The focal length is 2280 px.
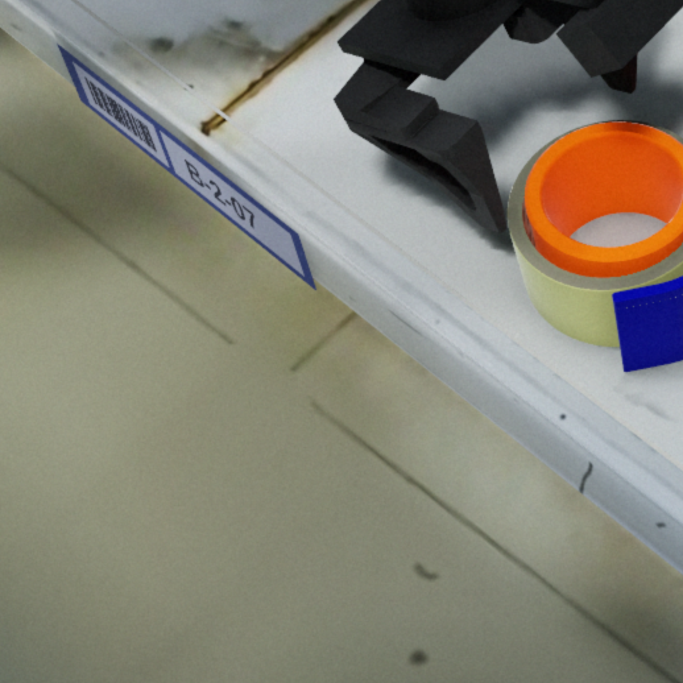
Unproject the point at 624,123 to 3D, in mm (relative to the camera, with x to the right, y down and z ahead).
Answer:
(122, -94, 982)

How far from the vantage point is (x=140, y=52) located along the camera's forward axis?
1136 millimetres

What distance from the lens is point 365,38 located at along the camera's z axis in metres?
0.928

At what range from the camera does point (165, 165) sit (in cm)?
116.2

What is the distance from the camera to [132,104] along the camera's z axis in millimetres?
1134

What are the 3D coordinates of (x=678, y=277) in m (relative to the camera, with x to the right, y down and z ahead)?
(0.140, -0.027, 0.952)

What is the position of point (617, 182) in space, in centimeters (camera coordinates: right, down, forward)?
(12.2, -7.0, 100.8)

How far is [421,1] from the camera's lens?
91.0 cm

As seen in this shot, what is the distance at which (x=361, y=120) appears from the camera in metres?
0.934

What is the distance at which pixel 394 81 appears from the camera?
937 mm

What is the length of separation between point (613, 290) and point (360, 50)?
0.145 meters

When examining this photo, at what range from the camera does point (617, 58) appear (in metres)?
0.848

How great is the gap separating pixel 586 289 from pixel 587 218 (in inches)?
3.18

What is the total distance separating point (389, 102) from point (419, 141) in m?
0.028

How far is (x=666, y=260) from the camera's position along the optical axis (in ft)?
3.113
